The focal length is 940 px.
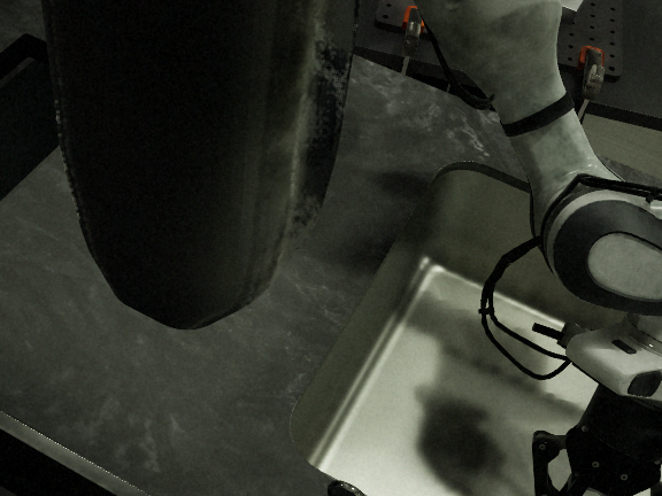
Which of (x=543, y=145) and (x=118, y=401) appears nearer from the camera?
(x=118, y=401)

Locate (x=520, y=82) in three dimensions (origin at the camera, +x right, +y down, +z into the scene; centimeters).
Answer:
(16.4, -14.4, 82.3)

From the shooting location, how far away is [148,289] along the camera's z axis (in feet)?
1.354

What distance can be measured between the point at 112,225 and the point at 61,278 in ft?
1.475

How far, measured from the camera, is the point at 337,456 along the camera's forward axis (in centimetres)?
90.0

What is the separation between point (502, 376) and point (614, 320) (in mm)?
143

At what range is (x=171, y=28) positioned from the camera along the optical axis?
297mm

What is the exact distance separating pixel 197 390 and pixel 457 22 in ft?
1.176

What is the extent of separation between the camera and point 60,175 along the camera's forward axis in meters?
0.890

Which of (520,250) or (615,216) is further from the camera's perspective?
(520,250)

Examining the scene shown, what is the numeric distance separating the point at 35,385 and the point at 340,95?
468 mm

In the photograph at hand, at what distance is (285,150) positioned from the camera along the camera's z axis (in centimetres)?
35.2

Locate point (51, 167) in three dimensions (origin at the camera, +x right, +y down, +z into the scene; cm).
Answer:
(-27.1, -7.8, 89.5)

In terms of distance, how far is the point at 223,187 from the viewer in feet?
1.149

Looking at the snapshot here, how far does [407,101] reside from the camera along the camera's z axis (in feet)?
3.373

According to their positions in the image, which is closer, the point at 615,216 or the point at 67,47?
the point at 67,47

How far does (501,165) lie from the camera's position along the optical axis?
983mm
